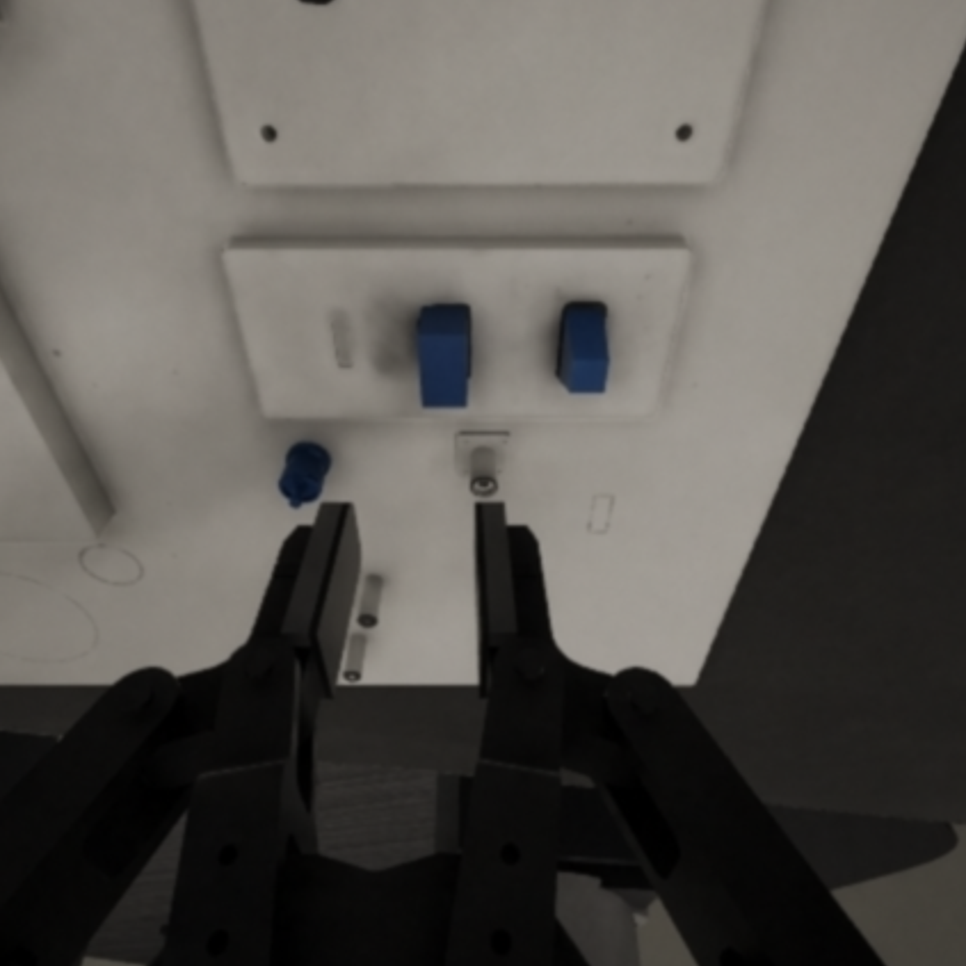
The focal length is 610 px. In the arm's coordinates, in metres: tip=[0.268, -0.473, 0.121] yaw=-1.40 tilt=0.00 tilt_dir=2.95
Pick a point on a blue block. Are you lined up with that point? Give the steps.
Blue block: at (592, 357)
Spot straight below the gripper: (427, 404)
Error right in the image ≈ 0.043 m
Error up in the image ≈ 0.029 m
Image right, in the arm's axes = (cos(yaw), sin(yaw)) = (cos(-1.40), sin(-1.40)) = (0.170, -0.985)
Image up, in the arm's axes = (-sin(yaw), cos(yaw)) = (0.985, 0.170)
Move = error right × image right + error up × image up = 0.043 × (0.170, -0.985) + 0.029 × (0.985, 0.170) = (0.036, -0.037) m
New position = tip + move = (0.268, -0.473) + (0.036, -0.037) = (0.304, -0.510) m
Distance to move = √(0.036² + (-0.037)²) = 0.052 m
Lined up (within 0.02 m)? 0.052 ≥ 0.02, so no
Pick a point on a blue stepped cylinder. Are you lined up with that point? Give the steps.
Blue stepped cylinder: at (316, 462)
Spot straight below the gripper: (427, 404)
Error right in the image ≈ -0.036 m
Error up in the image ≈ -0.019 m
Image right, in the arm's axes = (cos(yaw), sin(yaw)) = (cos(-1.40), sin(-1.40)) = (0.170, -0.985)
Image up, in the arm's axes = (-sin(yaw), cos(yaw)) = (0.985, 0.170)
Move = error right × image right + error up × image up = -0.036 × (0.170, -0.985) + (-0.019) × (0.985, 0.170) = (-0.025, 0.032) m
New position = tip + move = (0.268, -0.473) + (-0.025, 0.032) = (0.243, -0.441) m
Distance to move = √((-0.025)² + 0.032²) = 0.041 m
Lined up (within 0.02 m)? 0.041 ≥ 0.02, so no
